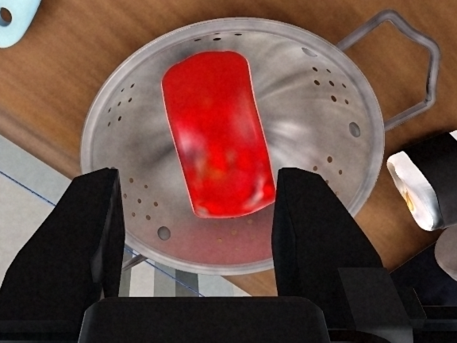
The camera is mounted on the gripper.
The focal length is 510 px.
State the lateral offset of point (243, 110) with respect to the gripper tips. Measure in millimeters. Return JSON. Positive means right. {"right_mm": 13}
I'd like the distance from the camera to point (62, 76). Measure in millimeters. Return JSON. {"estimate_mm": 182}
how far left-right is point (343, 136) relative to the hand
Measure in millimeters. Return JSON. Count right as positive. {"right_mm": 49}
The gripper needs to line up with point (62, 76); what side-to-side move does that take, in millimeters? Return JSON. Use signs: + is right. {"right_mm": -50}
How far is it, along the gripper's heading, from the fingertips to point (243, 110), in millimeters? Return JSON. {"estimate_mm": 31}
